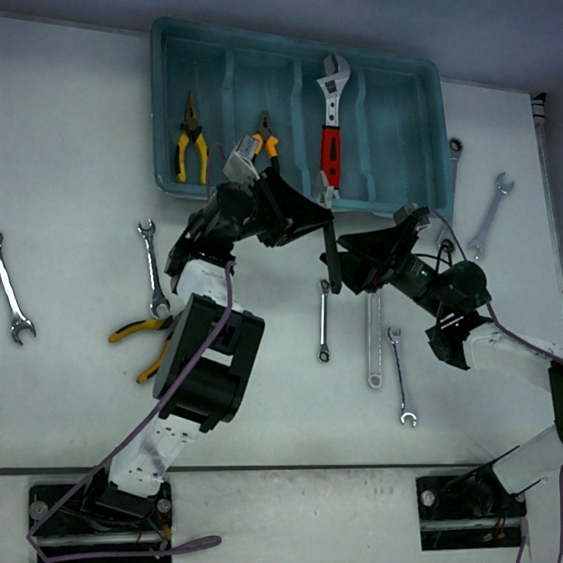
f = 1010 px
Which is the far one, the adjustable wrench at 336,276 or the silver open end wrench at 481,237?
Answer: The silver open end wrench, it's more distant.
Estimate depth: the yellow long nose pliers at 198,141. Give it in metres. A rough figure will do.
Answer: About 1.6 metres.
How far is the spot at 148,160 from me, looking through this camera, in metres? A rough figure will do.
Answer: Depth: 1.6 metres.
